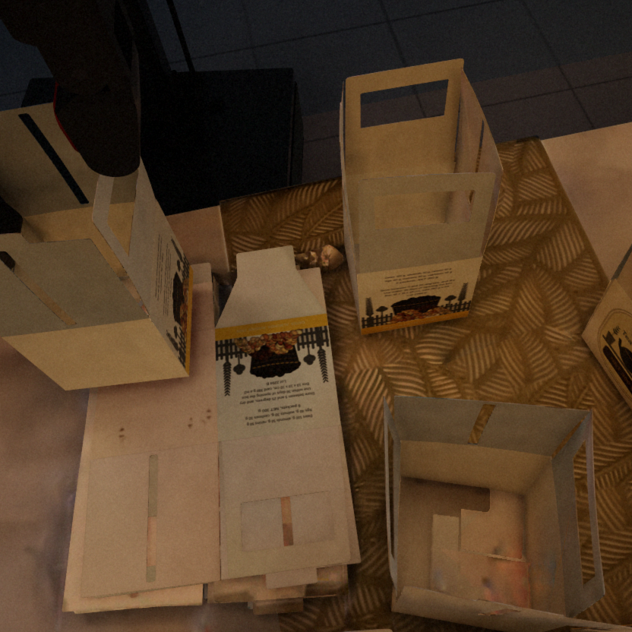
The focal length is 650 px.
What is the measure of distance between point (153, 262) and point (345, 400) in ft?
0.691

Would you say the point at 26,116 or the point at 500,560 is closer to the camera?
the point at 500,560

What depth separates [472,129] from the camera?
0.481 metres

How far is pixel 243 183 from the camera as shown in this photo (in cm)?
109.6

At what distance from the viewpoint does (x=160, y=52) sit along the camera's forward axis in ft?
3.358

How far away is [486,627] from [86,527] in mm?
306

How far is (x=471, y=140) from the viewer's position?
49.2cm

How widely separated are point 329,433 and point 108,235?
0.804 ft

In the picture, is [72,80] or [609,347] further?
[609,347]

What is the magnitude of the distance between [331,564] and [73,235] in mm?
320

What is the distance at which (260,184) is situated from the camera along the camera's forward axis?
1.093 m

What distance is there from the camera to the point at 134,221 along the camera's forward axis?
0.418 m

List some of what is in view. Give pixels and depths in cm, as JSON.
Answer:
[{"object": "cream cardboard packaging", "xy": [104, 603], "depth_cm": 48.7}]

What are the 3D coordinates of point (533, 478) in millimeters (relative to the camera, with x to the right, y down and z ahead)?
(160, 119, 477)

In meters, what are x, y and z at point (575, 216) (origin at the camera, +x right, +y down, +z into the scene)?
(0.260, -0.100, 0.639)

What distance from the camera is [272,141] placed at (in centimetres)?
113.5

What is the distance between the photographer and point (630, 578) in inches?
19.16

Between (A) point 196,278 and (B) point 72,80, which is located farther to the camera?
(A) point 196,278
